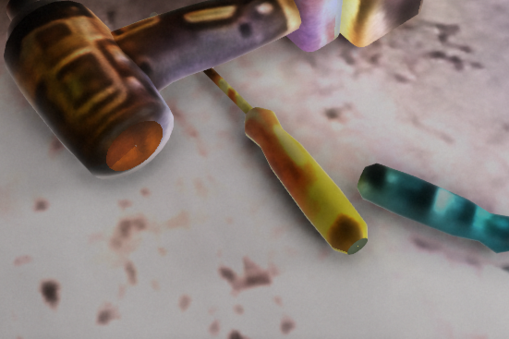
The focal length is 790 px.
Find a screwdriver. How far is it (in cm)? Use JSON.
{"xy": [297, 173], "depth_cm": 41.8}
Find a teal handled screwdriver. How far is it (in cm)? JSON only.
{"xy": [421, 196], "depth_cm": 40.6}
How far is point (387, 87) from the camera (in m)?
0.478
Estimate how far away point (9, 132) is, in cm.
47.3
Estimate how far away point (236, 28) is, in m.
0.453
